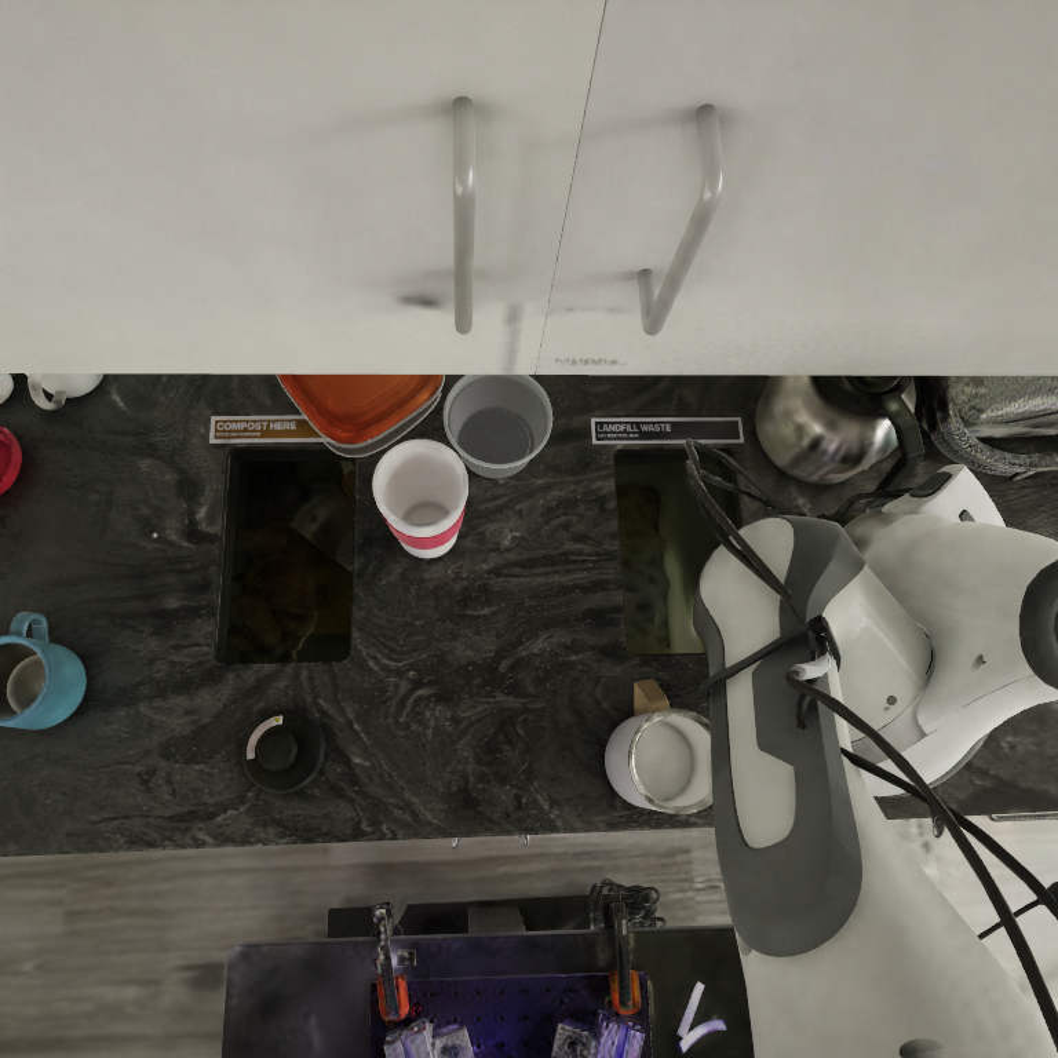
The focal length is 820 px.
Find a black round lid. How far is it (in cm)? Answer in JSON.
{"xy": [292, 744], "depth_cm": 79.5}
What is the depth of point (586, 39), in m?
0.252
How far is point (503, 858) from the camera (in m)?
1.626
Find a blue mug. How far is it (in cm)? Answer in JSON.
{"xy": [40, 674], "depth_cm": 82.7}
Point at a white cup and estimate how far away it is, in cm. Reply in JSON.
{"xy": [420, 503], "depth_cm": 90.6}
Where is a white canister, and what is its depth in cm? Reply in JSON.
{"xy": [672, 747], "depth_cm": 83.6}
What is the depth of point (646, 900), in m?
1.548
